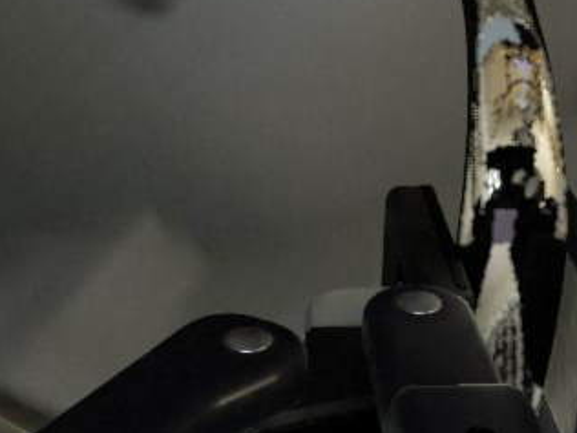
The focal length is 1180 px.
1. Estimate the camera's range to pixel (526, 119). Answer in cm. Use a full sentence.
Relative to the camera, pixel (526, 119) sits at a depth of 13.8 cm.
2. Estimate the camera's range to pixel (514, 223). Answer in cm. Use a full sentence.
Relative to the camera, pixel (514, 223) sits at a depth of 14.0 cm.
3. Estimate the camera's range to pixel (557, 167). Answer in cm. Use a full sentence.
Relative to the camera, pixel (557, 167) sits at a depth of 13.9 cm.
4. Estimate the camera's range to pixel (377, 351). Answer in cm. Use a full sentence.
Relative to the camera, pixel (377, 351) sits at a depth of 11.8 cm.
